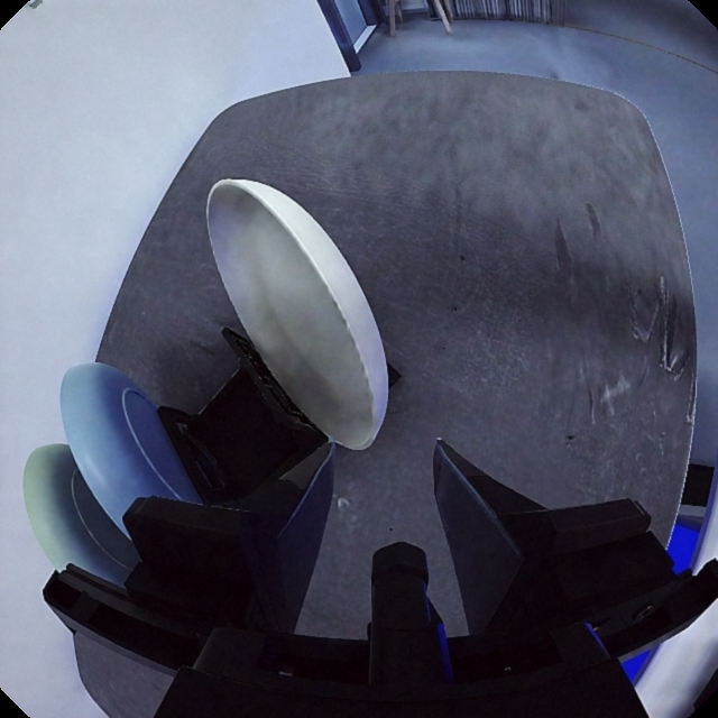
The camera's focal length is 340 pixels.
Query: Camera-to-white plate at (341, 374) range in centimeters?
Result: 23.5 cm
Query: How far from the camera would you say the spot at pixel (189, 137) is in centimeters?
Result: 49.4 cm
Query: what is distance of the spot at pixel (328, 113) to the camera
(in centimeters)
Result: 40.6 cm
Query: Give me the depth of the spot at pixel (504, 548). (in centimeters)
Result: 6.2 cm
